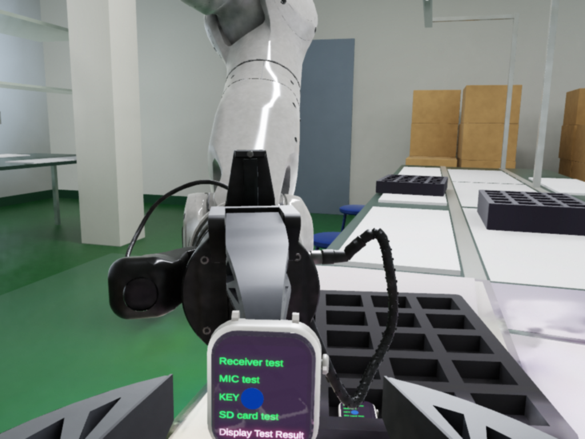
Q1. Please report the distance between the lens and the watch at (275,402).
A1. around 16.0 centimeters

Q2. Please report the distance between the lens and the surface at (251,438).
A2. around 16.2 centimeters

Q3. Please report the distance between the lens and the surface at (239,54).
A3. around 53.3 centimeters

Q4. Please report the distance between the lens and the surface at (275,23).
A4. around 53.8 centimeters

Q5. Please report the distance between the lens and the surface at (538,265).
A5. around 116.7 centimeters

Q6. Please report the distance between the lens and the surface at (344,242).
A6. around 136.7 centimeters

